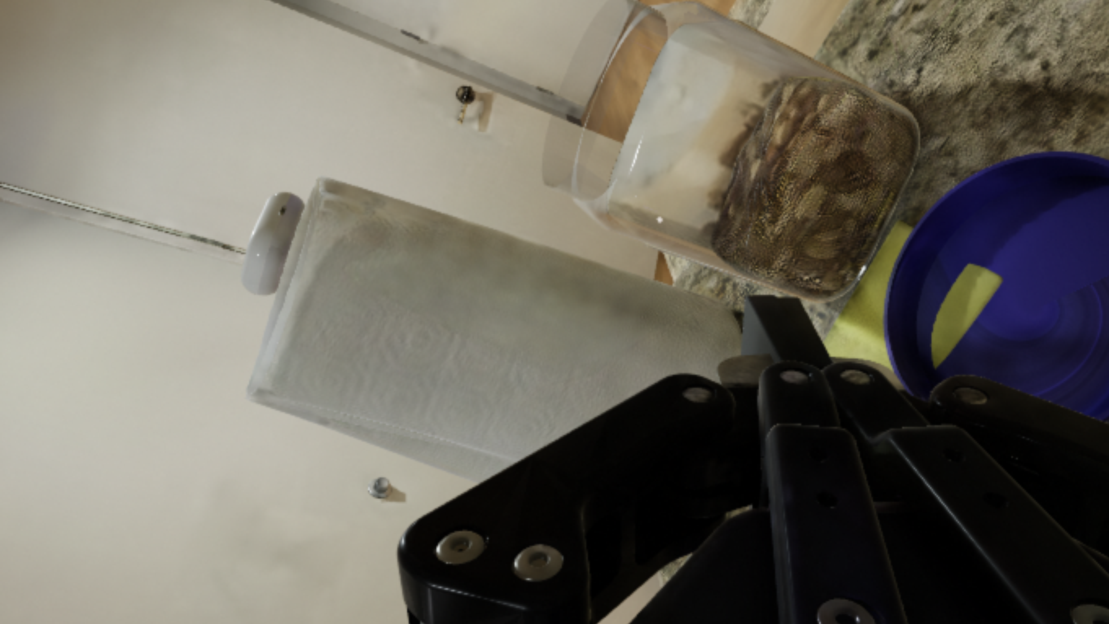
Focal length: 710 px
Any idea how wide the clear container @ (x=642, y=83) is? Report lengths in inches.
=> 4.5 inches
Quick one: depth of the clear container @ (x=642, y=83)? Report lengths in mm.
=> The depth is 326 millimetres.
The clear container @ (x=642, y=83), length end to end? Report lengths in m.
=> Best guess, 0.201 metres.
